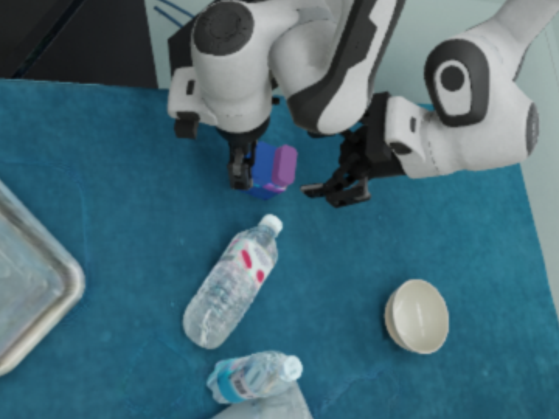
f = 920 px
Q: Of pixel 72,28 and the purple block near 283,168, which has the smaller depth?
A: The purple block near 283,168
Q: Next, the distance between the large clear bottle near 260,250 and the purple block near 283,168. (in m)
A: Roughly 0.13m
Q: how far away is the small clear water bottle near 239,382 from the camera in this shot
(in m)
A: Roughly 1.19m
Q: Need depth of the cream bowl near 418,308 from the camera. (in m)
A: Roughly 1.50m
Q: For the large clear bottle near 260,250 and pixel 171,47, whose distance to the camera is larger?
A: Pixel 171,47
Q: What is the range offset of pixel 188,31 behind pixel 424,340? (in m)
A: Roughly 0.27m
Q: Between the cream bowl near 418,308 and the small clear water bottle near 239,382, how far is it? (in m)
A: Roughly 0.42m
